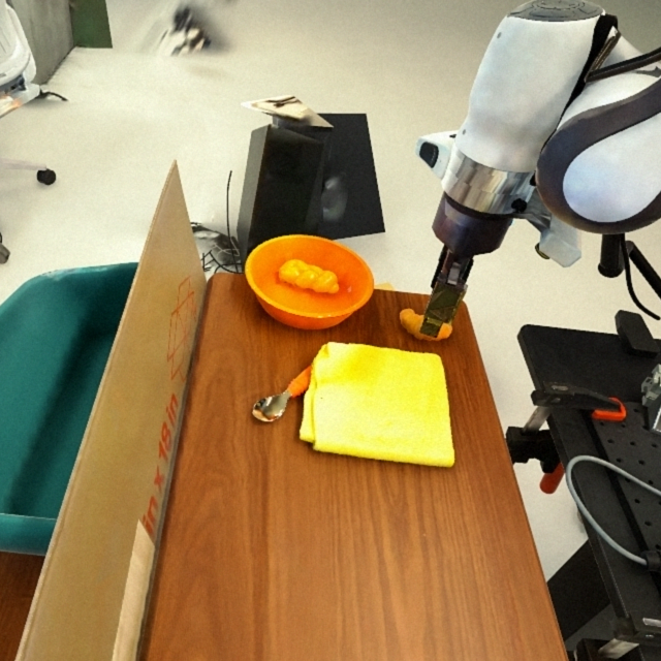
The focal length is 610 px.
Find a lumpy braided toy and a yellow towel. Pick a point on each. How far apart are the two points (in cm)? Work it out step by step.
Lumpy braided toy: at (287, 272), depth ≈ 78.8 cm
Yellow towel: at (343, 385), depth ≈ 66.2 cm
Difference across the image ≈ 14.6 cm
Depth difference = 78.8 − 66.2 = 12.6 cm
Straight-line distance = √(difference across the image² + depth difference²) = √(14.6² + 12.6²) = 19.3 cm
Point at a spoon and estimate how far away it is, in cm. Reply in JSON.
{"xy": [272, 406], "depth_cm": 65.4}
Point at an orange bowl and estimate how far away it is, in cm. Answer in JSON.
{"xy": [329, 306], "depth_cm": 78.0}
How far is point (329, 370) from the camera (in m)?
0.663
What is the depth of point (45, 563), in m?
0.354
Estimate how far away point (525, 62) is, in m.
0.498
